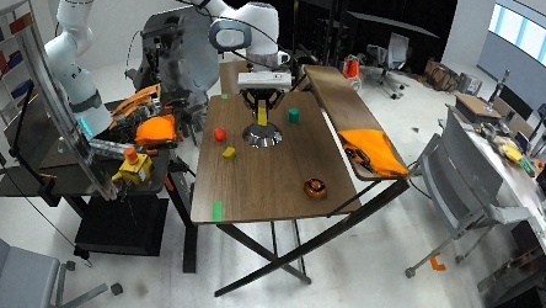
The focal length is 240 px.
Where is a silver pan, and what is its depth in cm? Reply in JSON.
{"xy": [260, 133], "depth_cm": 75.8}
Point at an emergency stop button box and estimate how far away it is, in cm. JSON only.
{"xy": [135, 162], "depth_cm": 60.9}
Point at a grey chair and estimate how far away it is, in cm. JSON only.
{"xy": [449, 187], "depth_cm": 84.7}
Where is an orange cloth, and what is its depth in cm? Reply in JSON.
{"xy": [371, 150], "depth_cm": 51.0}
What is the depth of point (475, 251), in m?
1.115
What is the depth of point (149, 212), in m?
1.155
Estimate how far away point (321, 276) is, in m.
1.128
